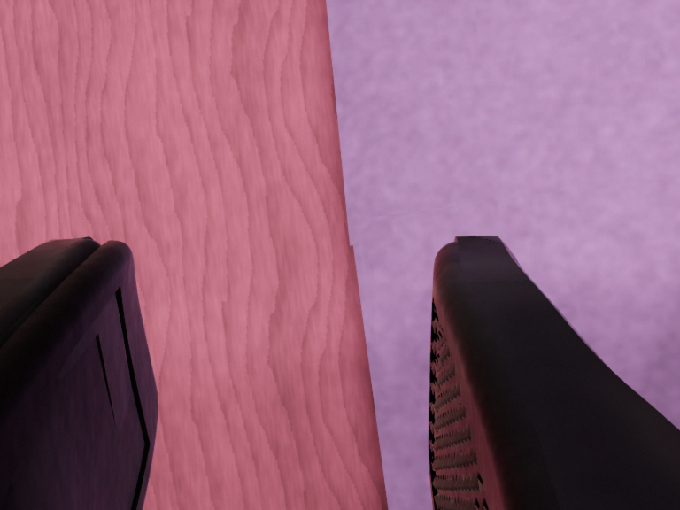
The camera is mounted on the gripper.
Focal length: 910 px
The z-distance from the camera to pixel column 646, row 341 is 170 mm.
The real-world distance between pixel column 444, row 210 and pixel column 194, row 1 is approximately 76 mm.
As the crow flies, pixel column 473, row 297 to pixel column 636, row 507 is 27 mm.
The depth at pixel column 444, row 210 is 181 mm.
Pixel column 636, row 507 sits 45 mm from the camera.
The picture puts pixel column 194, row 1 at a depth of 206 mm.
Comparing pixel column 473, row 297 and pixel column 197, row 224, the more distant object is pixel column 197, row 224.
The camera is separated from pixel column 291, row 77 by 199 mm.
